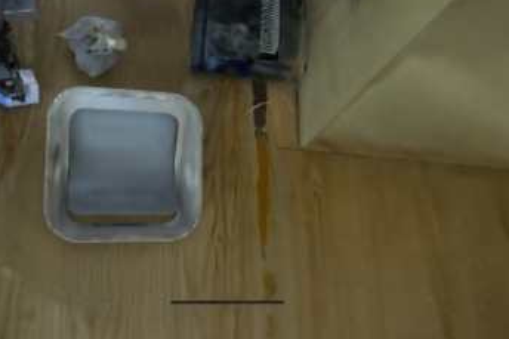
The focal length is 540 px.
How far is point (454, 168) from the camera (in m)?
1.22
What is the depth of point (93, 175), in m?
0.94
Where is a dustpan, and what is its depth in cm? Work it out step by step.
Location: (237, 31)
Edges: (194, 9), (301, 18)
Size in pixels = sqrt((301 - 194)**2 + (18 - 9)**2) = 107 px
Real size ~ 22.5 cm
Depth = focal length * real size / size in pixels = 540 * 22.5 / 107 = 113.6 cm
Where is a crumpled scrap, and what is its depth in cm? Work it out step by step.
Location: (101, 54)
Edges: (81, 18), (112, 65)
Size in pixels = sqrt((112 - 81)**2 + (65 - 18)**2) = 56 px
Real size ~ 9.7 cm
Depth = focal length * real size / size in pixels = 540 * 9.7 / 56 = 93.5 cm
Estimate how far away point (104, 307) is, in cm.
87.6
